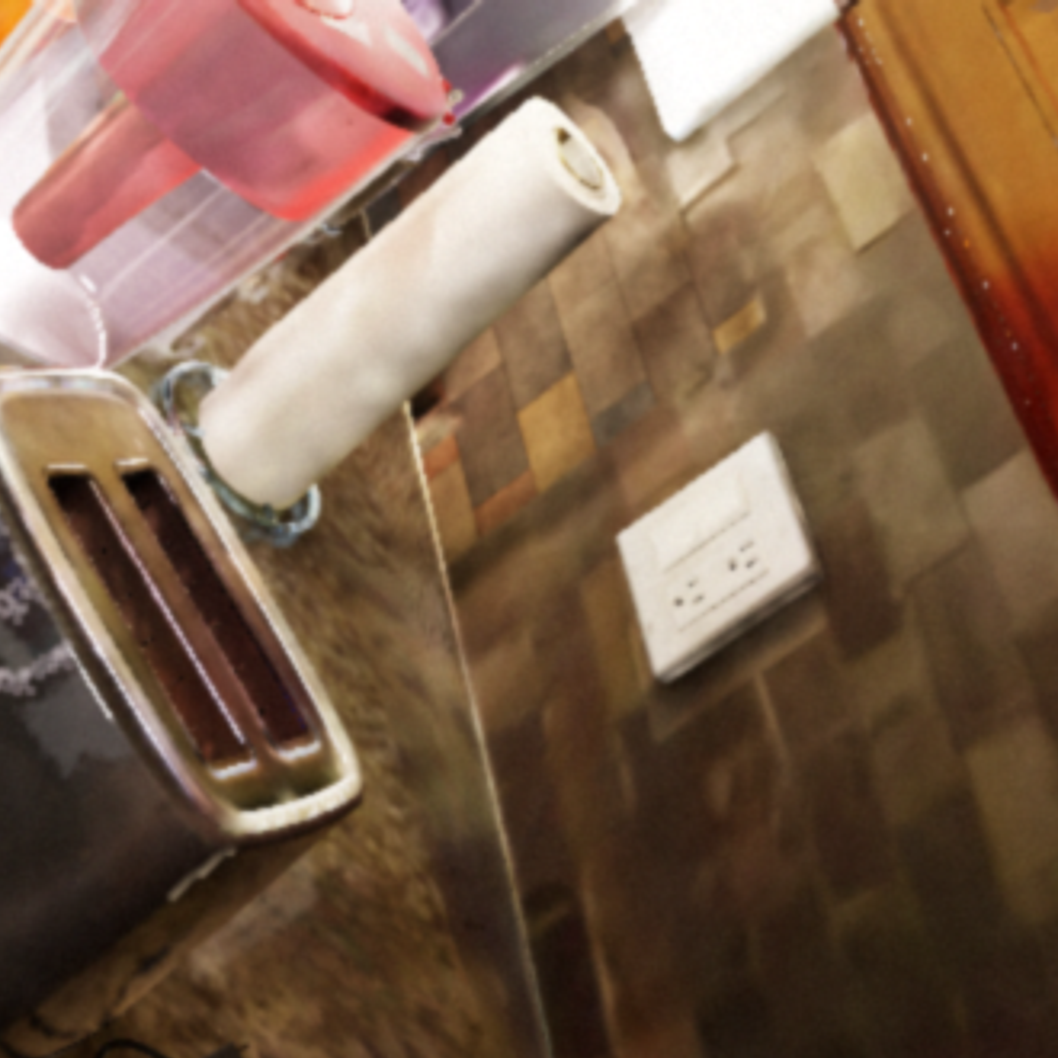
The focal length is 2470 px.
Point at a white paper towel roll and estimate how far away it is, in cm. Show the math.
Pixel: (267, 444)
Edge pixels: (218, 474), (588, 141)
Size in pixels = √((588 - 218)² + (474 - 141)²) = 498 px
True size ≈ 29.0 cm
Distance from the camera = focal length × true size / size in pixels = 2470 × 29.0 / 498 = 143.8 cm
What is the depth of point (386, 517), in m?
1.608
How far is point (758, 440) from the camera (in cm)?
145.8
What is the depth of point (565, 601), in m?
1.529
